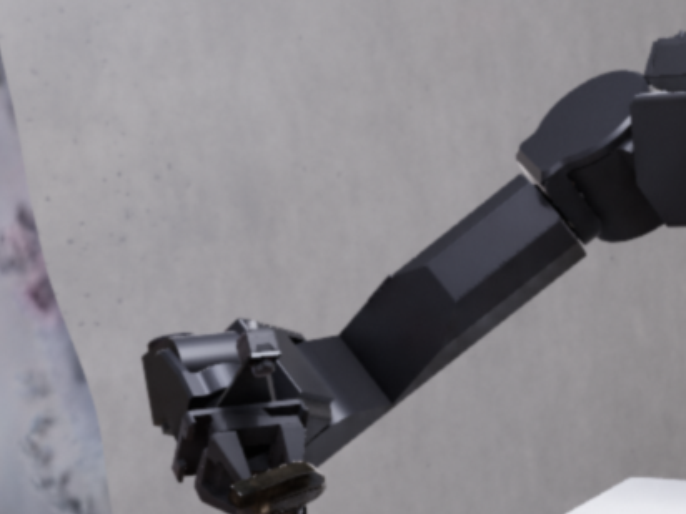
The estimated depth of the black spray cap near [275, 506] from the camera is 203 cm.
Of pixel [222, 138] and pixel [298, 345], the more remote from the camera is pixel [222, 138].
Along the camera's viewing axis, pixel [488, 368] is 334 cm out.
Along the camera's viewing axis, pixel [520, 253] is 242 cm out.
